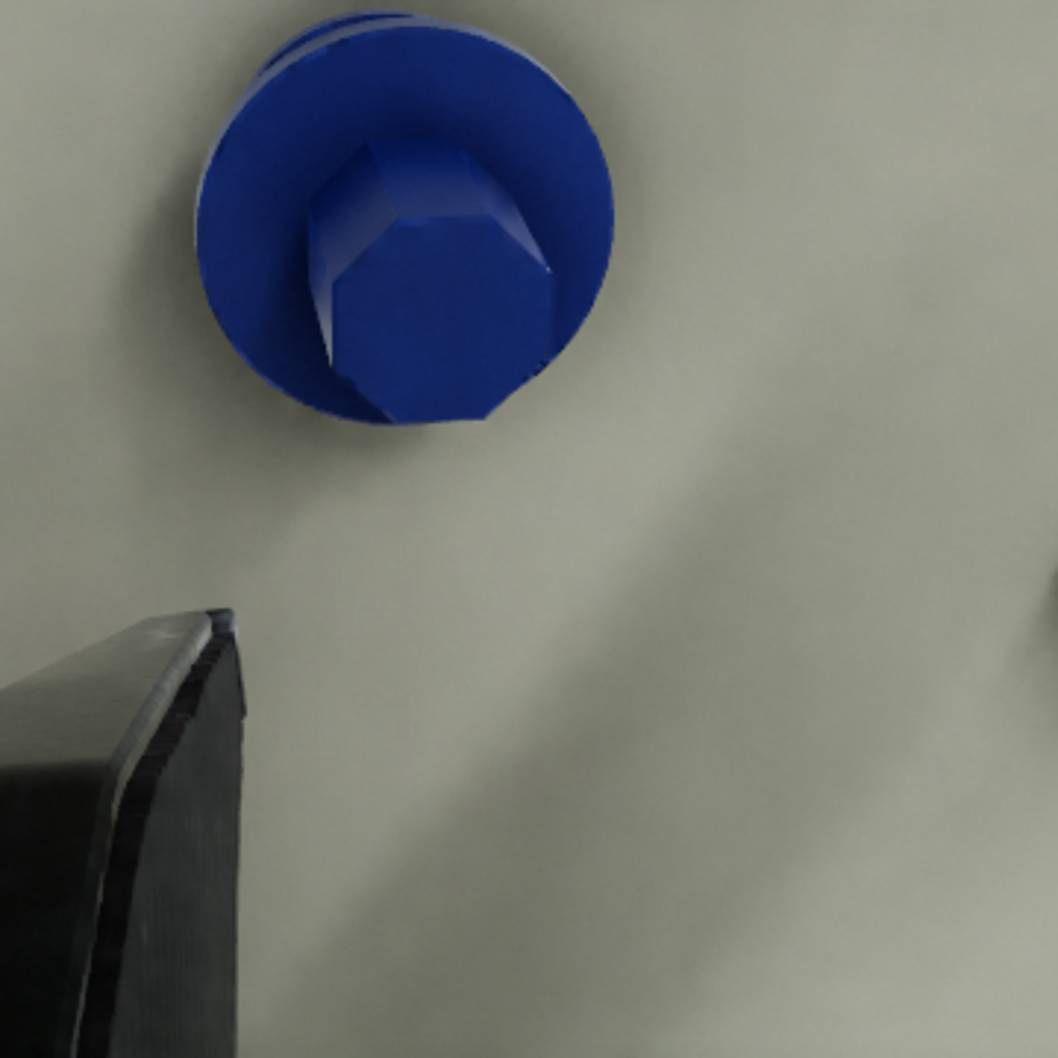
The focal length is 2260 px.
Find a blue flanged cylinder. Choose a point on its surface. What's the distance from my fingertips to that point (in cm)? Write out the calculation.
Where the fingertips would meet: pixel (652, 614), depth ≈ 10.6 cm
Blue flanged cylinder: pixel (386, 163), depth ≈ 11.7 cm
Ahead = object depth - fingertip depth = 11.7 - 10.6 = 1.1 cm
Right of the fingertips ≈ -1.3 cm
Down from the fingertips ≈ -2.3 cm
Straight-line distance = sqrt(ahead^2 + right^2 + down^2) = sqrt(1.1^2 + (-1.3)^2 + (-2.3)^2) = 2.9 cm
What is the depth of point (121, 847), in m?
0.073
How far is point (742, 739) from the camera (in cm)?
16.2
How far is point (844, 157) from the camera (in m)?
0.142
